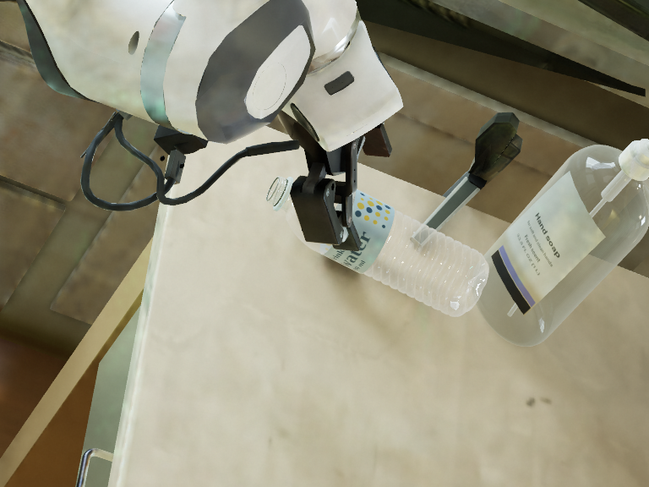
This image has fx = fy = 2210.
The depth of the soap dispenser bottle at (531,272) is 6 ft.
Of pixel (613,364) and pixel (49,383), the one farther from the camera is pixel (49,383).
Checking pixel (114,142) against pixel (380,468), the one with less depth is pixel (380,468).
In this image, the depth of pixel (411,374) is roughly 6 ft.
